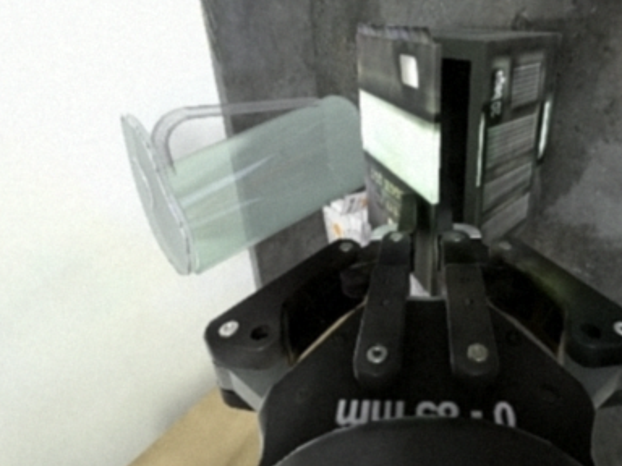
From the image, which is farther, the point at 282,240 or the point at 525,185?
the point at 282,240

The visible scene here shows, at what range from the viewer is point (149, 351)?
0.489m

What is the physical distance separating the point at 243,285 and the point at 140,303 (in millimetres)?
103

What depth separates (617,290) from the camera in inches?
8.00

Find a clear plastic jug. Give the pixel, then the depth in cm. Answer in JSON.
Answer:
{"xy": [272, 177], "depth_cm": 31.8}

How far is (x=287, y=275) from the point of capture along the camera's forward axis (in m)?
0.141

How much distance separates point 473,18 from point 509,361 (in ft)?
0.729

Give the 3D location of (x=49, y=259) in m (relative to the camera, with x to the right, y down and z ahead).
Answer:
(-0.193, 0.010, 0.396)

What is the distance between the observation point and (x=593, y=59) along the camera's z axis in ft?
0.510

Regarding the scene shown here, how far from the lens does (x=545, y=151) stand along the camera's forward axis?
0.203 metres

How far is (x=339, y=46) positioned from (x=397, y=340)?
0.326 meters

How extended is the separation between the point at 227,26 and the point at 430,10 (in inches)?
7.42

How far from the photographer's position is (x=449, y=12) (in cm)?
22.4

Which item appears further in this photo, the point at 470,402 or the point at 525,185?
the point at 525,185

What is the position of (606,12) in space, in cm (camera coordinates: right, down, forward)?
(15.7, -11.7, 14.0)

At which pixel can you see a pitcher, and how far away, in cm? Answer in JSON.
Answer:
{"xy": [136, 143], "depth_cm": 30.6}

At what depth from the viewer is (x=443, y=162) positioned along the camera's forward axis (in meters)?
0.273

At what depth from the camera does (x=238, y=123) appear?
1.279ft

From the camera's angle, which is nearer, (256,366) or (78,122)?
(256,366)
